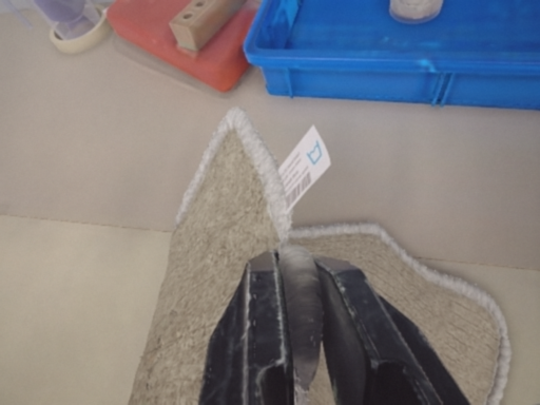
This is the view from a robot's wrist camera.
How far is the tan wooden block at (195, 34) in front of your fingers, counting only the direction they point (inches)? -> 12.4
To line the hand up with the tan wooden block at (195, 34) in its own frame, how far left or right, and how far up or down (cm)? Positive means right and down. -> [-7.7, -9.2]
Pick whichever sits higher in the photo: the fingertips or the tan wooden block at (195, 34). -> the tan wooden block at (195, 34)
